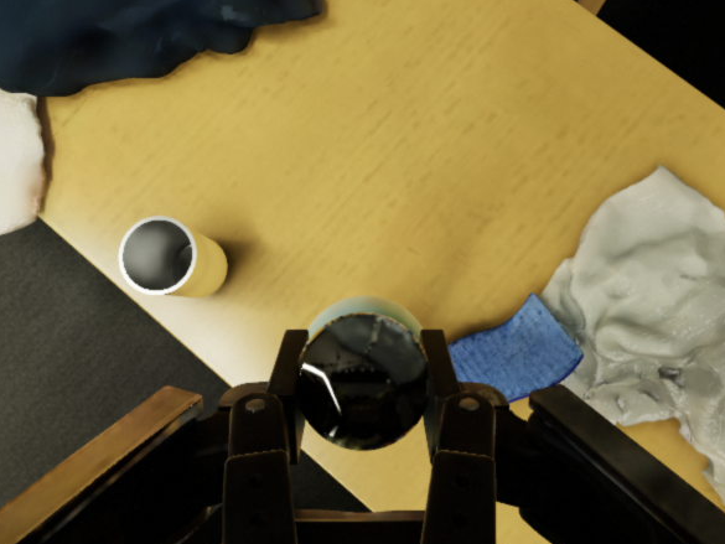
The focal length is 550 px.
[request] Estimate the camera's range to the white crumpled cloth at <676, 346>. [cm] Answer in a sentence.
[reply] Along the camera's viewing axis, the white crumpled cloth at <676, 346> is 38.4 cm out.
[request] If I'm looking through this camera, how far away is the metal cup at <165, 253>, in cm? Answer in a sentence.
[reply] In this image, the depth of the metal cup at <165, 253> is roughly 46.4 cm.
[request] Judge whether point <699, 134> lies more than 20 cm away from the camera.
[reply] yes
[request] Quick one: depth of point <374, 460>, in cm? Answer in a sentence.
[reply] The distance between the lens and point <374, 460> is 45.5 cm.
